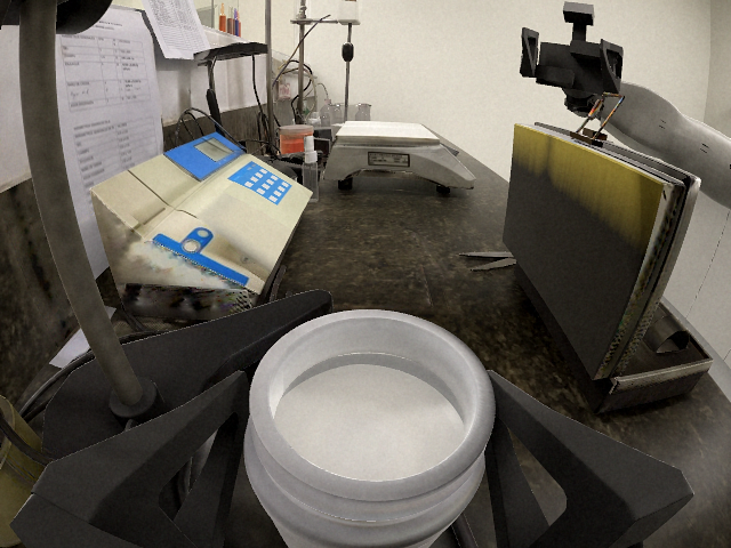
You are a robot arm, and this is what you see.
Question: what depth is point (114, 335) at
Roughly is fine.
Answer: 13 centimeters

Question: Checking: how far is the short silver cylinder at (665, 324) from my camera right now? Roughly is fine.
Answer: 20 centimeters

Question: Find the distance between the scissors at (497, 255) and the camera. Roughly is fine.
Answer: 40 centimeters

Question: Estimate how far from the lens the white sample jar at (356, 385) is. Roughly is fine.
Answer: 14 centimeters

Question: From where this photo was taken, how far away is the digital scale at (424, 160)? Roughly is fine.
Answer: 58 centimeters

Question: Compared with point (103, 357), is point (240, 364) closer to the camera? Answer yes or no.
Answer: No

